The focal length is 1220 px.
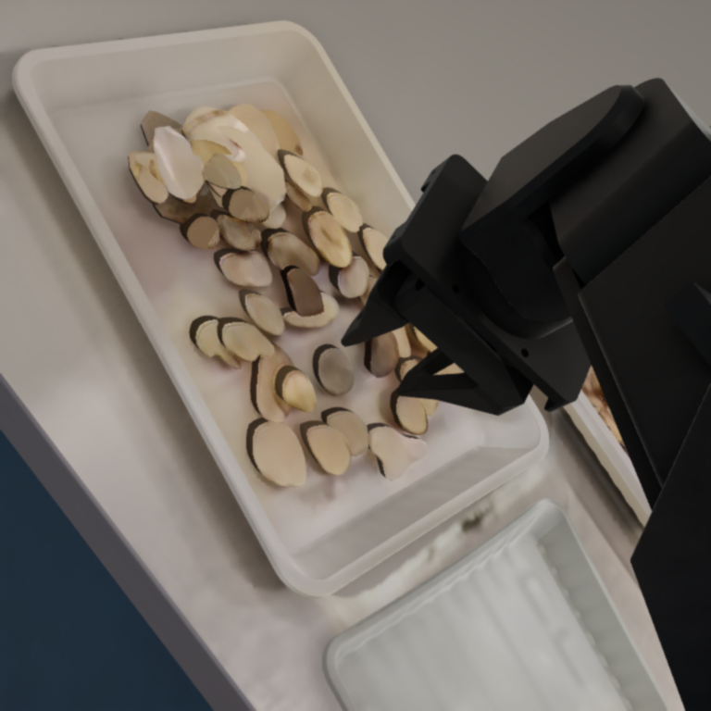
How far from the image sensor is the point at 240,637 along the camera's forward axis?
1.655 feet

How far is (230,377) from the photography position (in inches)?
21.98

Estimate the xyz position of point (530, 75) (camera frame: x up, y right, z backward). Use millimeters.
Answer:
(193, 120, -840)

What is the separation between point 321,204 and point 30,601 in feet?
2.541

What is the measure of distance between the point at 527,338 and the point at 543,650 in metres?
0.185

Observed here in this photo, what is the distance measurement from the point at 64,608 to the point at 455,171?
914 millimetres

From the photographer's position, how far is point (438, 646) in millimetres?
565

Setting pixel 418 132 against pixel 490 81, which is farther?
pixel 490 81

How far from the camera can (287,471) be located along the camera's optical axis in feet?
1.800

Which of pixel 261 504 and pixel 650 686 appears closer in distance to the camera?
pixel 261 504

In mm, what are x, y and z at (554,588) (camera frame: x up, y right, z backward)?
(-120, 102, -629)

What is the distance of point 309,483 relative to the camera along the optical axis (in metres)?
0.560

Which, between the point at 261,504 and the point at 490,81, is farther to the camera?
the point at 490,81

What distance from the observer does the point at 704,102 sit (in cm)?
99.0

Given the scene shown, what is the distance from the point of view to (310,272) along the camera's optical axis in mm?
607

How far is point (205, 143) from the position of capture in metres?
0.593

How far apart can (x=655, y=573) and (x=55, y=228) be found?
0.343 metres
